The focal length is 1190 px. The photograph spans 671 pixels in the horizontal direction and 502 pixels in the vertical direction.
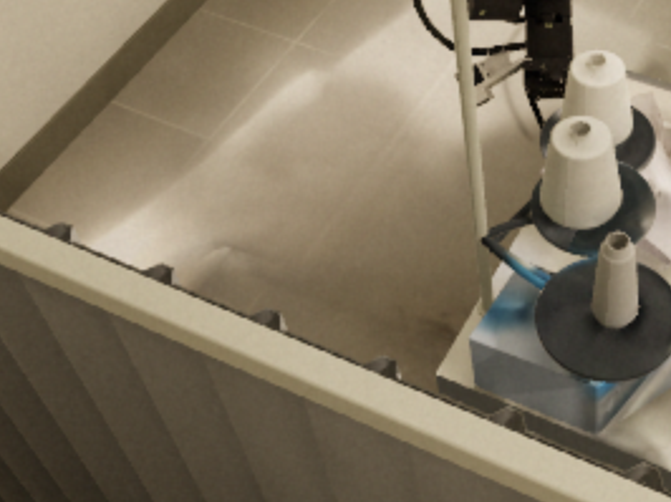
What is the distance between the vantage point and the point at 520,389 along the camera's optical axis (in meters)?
1.219

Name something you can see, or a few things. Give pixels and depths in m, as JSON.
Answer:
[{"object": "thread stand disc", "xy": [573, 336], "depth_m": 1.107}]

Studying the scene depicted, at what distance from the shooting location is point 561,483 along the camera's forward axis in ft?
2.732

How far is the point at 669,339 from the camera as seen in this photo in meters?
1.089

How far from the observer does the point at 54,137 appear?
2.627 meters

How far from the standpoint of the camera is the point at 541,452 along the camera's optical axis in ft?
2.785

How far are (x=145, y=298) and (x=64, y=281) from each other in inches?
3.09

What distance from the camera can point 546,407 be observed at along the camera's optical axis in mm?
1218

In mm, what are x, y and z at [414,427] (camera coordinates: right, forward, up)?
(59, 879, -128)

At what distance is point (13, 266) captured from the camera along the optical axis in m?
1.056

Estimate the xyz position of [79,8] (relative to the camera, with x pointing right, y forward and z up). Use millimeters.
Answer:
(-536, 2560, 513)

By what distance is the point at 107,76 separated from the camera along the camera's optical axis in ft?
8.864
